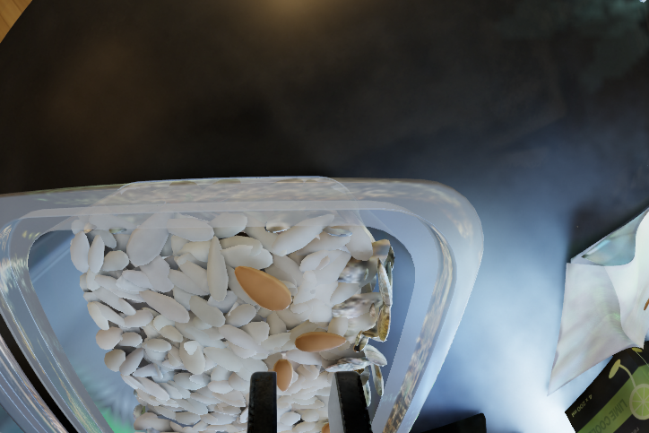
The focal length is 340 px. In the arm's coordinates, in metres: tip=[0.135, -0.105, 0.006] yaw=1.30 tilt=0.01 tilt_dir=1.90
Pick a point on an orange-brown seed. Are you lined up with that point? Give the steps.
Orange-brown seed: at (264, 293)
Where the gripper would land: (302, 358)
Error right in the picture ≈ -0.011 m
Error up in the picture ≈ 0.030 m
Picture right, in the arm's axes = (cos(yaw), sin(yaw)) = (cos(1.30), sin(1.30)) = (0.267, 0.964)
Picture up, in the arm's axes = (-sin(yaw), cos(yaw)) = (-0.964, 0.267)
Move = error right × picture right + error up × picture up = -0.011 × (0.267, 0.964) + 0.030 × (-0.964, 0.267) = (-0.032, -0.003) m
Goal = tip + move = (0.135, -0.105) + (-0.032, -0.003) = (0.103, -0.108) m
Length of the move = √((-0.032)² + (-0.003)²) = 0.032 m
Lined up (within 0.02 m)? 0.032 ≥ 0.02, so no
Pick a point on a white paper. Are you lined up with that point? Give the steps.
White paper: at (620, 280)
Where the gripper would land: (302, 358)
Error right in the picture ≈ 0.199 m
Error up in the picture ≈ 0.000 m
Picture right, in the arm's axes = (cos(yaw), sin(yaw)) = (cos(1.30), sin(1.30)) = (0.267, 0.964)
Picture up, in the arm's axes = (-sin(yaw), cos(yaw)) = (-0.964, 0.267)
Move = error right × picture right + error up × picture up = 0.199 × (0.267, 0.964) + 0.000 × (-0.964, 0.267) = (0.053, 0.192) m
Goal = tip + move = (0.135, -0.105) + (0.053, 0.192) = (0.188, 0.087) m
Length of the move = √(0.053² + 0.192²) = 0.199 m
Lined up (within 0.02 m)? 0.199 ≥ 0.02, so no
